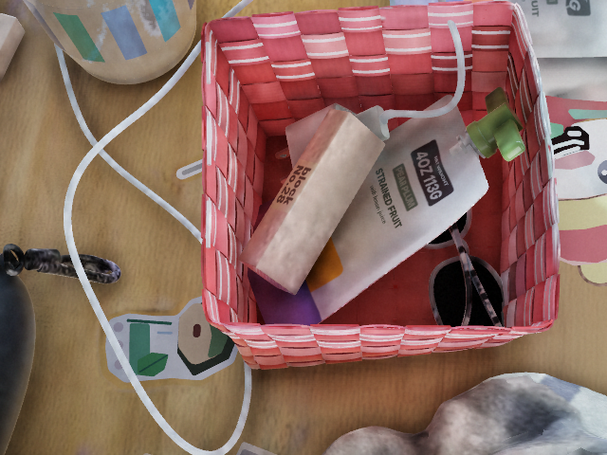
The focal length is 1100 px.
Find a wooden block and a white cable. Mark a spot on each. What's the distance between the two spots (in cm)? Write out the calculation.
Wooden block: at (300, 199), depth ≈ 44.6 cm
White cable: at (170, 433), depth ≈ 42.8 cm
Gap across the image ≈ 10.4 cm
Depth gap = 44.6 - 42.8 = 1.8 cm
Straight-line distance = √(gap across the image² + depth gap²) = √(10.4² + 1.8²) = 10.6 cm
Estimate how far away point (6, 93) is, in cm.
54.2
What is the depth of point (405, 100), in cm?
49.3
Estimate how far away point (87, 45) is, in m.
0.488
